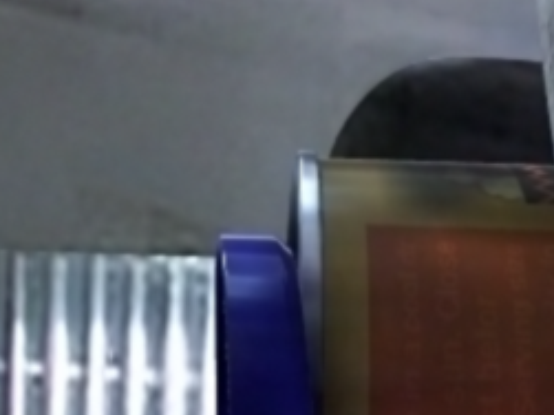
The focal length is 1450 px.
Q1. checking depth order, the spot at (274, 307) or the spot at (550, 80) nearer the camera?
A1. spot at (274, 307)

Q2. How far back from the lens is the blue lid seen at (252, 334), in cm? A rough figure will do. Just the number.
A2. 16

Q3. what depth is the spot at (502, 140) at
Give it in cm. A rough figure will do. Just the number.
A3. 155

Q4. quick q: the spot at (389, 98) farther from cam than the spot at (398, 252)? Answer yes or no.
A4. Yes.

Q5. How much distance separates the camera from the spot at (508, 327), in cm? A rough figure will do. Just the number.
A5. 17

Q6. More than 10 centimeters between the camera and the spot at (327, 279)? Answer yes or no.
A6. Yes.

Q7. For the log: distance between the blue lid seen at (252, 334) and the spot at (502, 140), in cm? A rough figure will do. Just the number.
A7. 141

